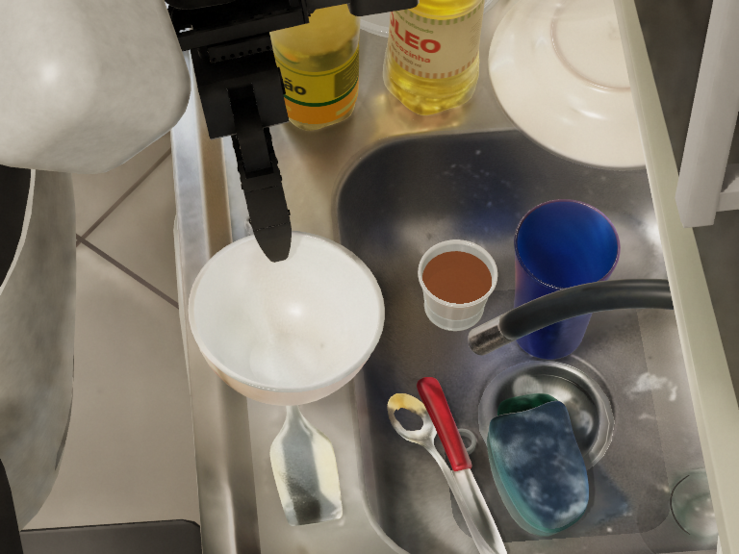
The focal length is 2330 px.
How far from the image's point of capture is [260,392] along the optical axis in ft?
5.16

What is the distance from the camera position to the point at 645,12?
1.13 metres

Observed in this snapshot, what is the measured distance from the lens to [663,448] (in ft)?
6.14

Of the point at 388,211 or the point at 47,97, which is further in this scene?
the point at 388,211

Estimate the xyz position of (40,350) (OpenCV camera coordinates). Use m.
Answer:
(-0.175, 0.039, 1.242)

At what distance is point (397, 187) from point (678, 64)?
0.86 meters

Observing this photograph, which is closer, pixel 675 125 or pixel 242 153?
pixel 675 125

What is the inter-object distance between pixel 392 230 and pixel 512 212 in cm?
10.3

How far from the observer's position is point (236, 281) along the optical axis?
1.65 meters

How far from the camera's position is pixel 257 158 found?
61.59 inches

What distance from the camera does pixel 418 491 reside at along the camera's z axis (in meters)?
1.84

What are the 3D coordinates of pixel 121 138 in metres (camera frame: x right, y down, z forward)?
(-0.121, -0.068, 1.134)

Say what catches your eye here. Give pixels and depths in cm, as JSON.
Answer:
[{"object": "white bowl", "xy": [281, 336], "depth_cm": 166.9}, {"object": "black tap spout", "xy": [484, 339], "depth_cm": 161.1}, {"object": "metal spoon", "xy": [425, 436], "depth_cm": 186.8}, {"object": "metal spatula", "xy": [312, 497], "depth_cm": 170.1}, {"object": "red handled knife", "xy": [458, 462], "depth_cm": 184.1}, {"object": "blue sponge", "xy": [556, 501], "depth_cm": 181.9}]

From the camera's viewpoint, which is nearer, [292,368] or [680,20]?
[680,20]

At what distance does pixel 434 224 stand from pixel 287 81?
20.6 cm

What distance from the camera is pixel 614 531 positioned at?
6.008 ft

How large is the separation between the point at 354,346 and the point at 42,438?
36.8 cm

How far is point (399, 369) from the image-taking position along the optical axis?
190.1 centimetres
